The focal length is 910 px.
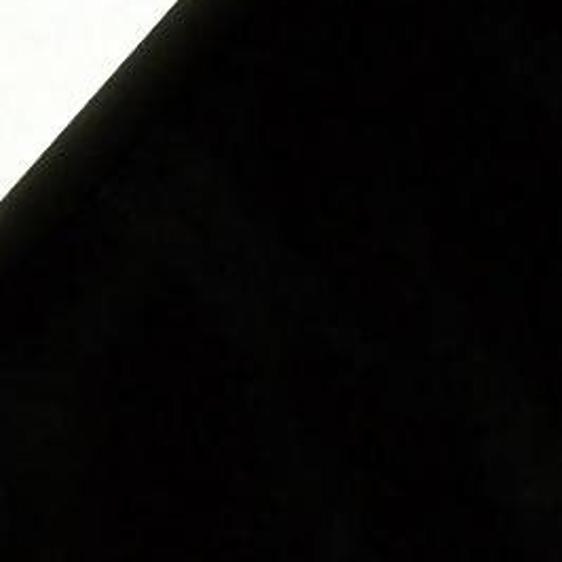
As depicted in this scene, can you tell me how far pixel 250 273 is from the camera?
1504 millimetres

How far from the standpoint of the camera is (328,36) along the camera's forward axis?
1536 mm

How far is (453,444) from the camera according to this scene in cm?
128.3

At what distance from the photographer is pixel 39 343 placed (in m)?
1.685

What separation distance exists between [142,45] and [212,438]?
28.80 inches

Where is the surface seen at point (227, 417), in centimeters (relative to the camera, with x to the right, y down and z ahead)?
(-8.7, 22.1, 146.4)

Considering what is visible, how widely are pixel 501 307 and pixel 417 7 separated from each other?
1.691 feet

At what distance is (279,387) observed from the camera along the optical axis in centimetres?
143.2

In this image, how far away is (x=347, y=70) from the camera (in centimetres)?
150.4

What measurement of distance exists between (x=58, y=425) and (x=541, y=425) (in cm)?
85.2

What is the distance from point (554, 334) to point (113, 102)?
0.928 metres

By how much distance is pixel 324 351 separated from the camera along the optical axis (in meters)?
1.410

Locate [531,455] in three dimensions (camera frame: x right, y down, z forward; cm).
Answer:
(34.2, 23.8, 123.0)

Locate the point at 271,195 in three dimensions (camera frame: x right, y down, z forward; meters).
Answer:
(-0.015, -0.141, 1.519)

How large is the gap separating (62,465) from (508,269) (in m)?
0.844

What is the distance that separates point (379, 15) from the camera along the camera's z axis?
149.9 centimetres

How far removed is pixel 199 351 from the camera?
4.976ft
